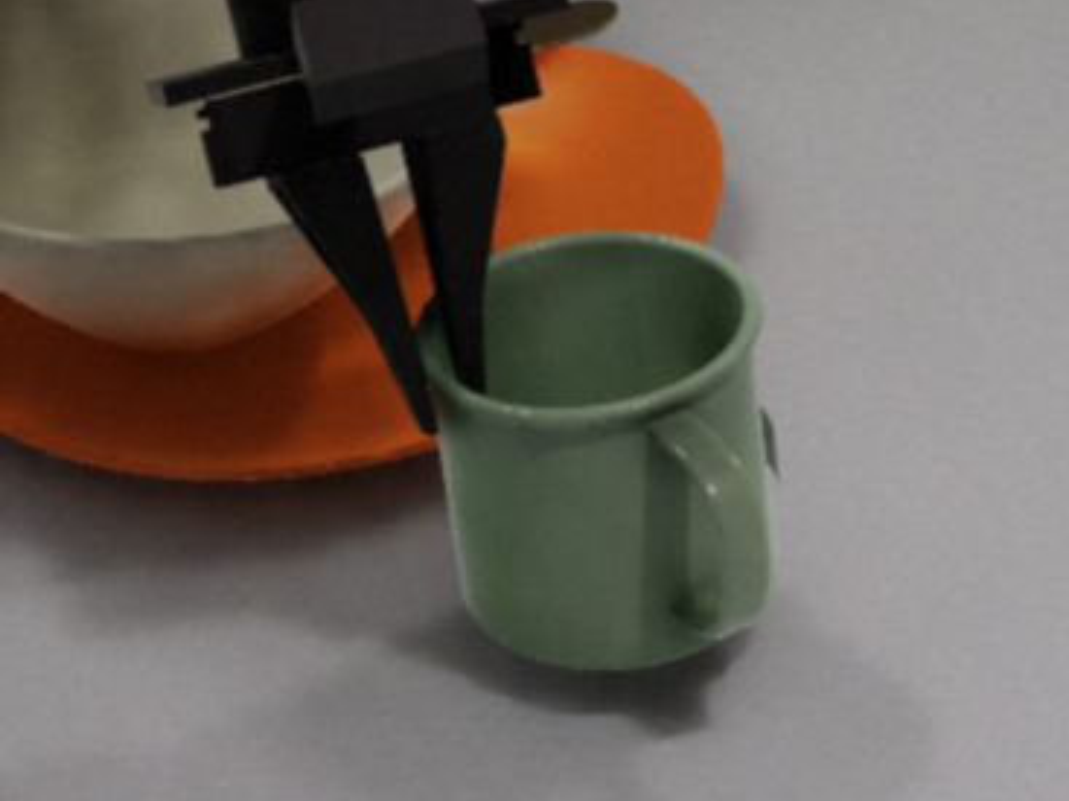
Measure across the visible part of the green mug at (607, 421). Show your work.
Real size ≈ 11.4 cm
Edges: (572, 233), (652, 663)
Size in the image = √((652 − 572)² + (663 − 233)²) = 437 px
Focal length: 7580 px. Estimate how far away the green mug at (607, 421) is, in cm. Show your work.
Distance from the camera = focal length × real size / size in the image = 7580 × 11.4 / 437 = 197.7 cm
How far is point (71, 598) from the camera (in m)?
1.98
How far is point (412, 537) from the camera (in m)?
2.00
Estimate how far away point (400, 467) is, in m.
2.02
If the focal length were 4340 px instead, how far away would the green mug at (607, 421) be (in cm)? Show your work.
Distance from the camera = focal length × real size / size in the image = 4340 × 11.4 / 437 = 113.2 cm
